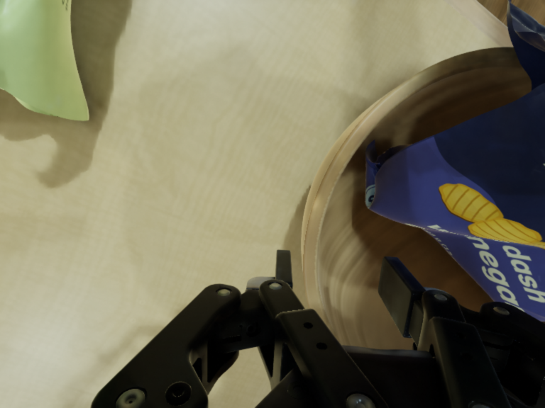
Quick one: gripper-relative move to point (32, 173), all three components? Answer in a sentence.
The move is 0.253 m to the left, 0.030 m up and 0.121 m forward.
Alignment to point (55, 88), two components please: lateral and vertical. Tell me briefly.
Approximately 0.181 m to the left and 0.097 m up.
How far does the TCP still need to travel forward to reach the level of point (55, 88)? Tell me briefly.
0.066 m more.
How far in front of the end effector tip, along its axis, is point (430, 122)? Tell me briefly.
About 0.162 m along the axis.
Which way should the end effector shift to line up with point (430, 122), left or right? Tell me briefly.
Confirmed: right.
